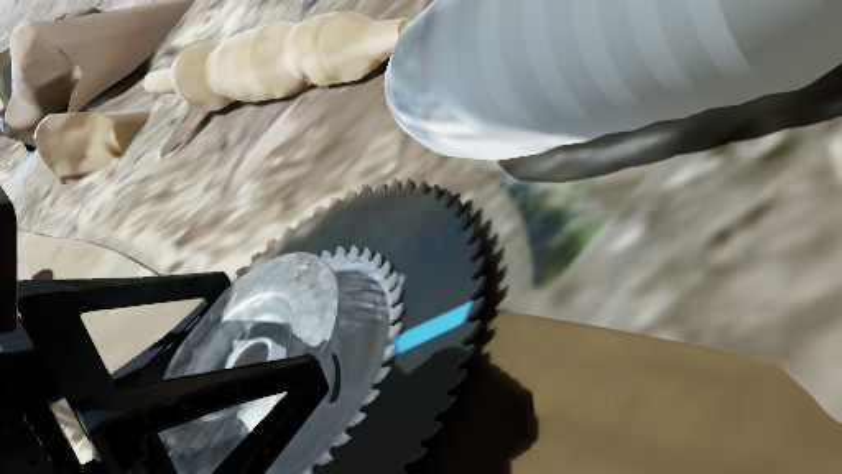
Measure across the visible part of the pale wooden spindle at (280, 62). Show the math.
Actual size ~ 3.6 cm
Opposite edges: (271, 23), (288, 95)
Size in pixels = sqrt((288 - 271)**2 + (95 - 23)**2) = 74 px
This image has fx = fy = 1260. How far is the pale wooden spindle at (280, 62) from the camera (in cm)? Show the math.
Distance from the camera = focal length * actual size / size in pixels = 1260 * 3.6 / 74 = 61.3 cm
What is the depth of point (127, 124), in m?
0.775
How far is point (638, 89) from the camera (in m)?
0.371
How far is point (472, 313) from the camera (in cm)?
41.3
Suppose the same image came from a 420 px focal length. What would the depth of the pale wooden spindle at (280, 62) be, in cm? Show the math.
Distance from the camera = focal length * actual size / size in pixels = 420 * 3.6 / 74 = 20.4 cm
